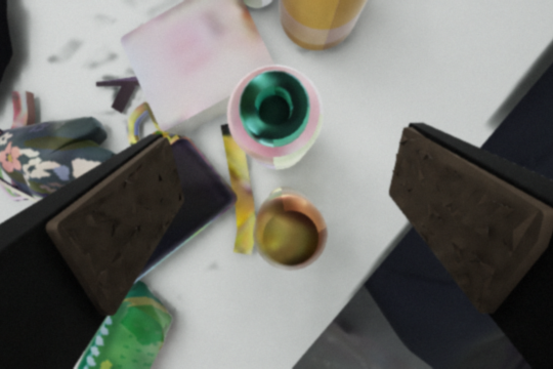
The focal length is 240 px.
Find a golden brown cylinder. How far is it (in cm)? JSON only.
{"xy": [297, 232], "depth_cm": 10.7}
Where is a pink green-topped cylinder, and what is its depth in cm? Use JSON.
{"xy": [274, 98], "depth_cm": 11.3}
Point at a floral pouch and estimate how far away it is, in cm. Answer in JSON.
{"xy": [67, 154], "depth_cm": 19.4}
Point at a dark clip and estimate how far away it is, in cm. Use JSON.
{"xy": [130, 81], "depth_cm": 21.5}
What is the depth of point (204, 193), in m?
0.207
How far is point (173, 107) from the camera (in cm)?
18.9
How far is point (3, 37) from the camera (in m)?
0.205
